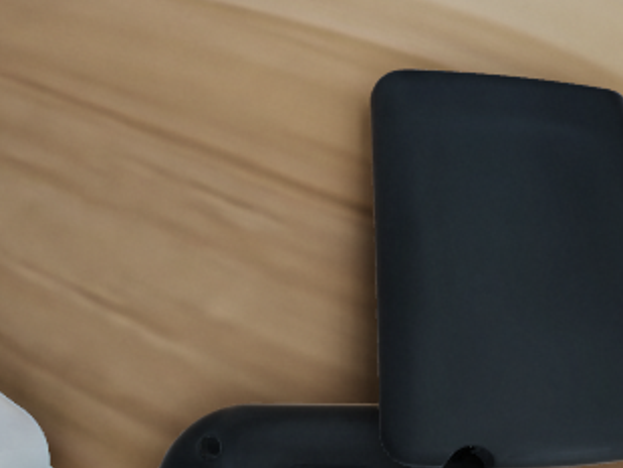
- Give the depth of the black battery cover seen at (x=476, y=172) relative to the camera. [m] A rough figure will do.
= 0.12
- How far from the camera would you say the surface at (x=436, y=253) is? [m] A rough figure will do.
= 0.11
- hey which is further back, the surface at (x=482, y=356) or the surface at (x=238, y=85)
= surface at (x=238, y=85)
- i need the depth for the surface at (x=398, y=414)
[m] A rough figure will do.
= 0.09
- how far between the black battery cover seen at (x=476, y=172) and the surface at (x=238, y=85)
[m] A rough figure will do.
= 0.06
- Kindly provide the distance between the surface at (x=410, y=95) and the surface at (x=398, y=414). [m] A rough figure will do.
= 0.07
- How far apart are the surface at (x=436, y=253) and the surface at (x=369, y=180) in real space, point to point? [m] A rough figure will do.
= 0.03
